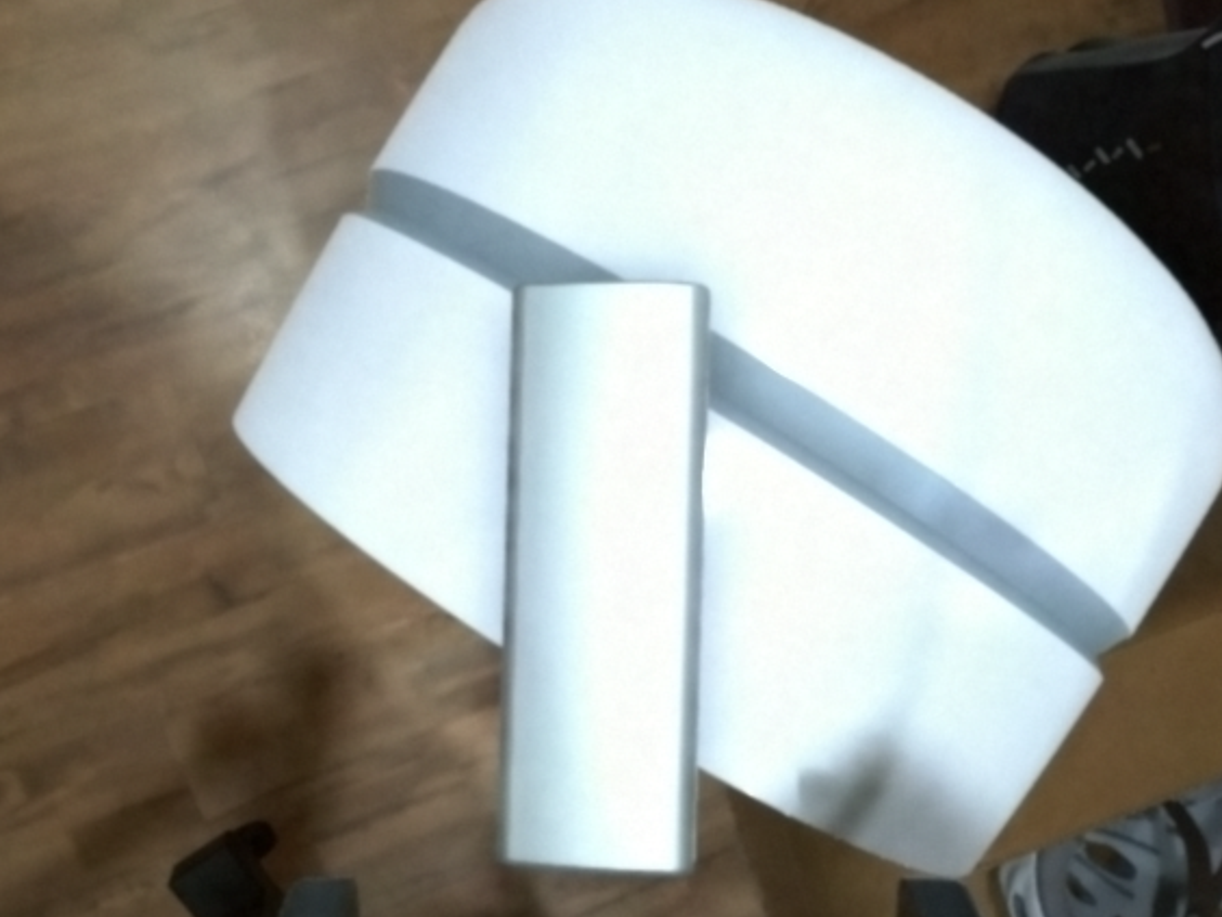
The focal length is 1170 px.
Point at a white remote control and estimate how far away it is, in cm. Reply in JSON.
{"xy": [596, 495], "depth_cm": 18.0}
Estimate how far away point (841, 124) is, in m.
0.184
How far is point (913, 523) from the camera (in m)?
0.193
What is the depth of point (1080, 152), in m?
1.083
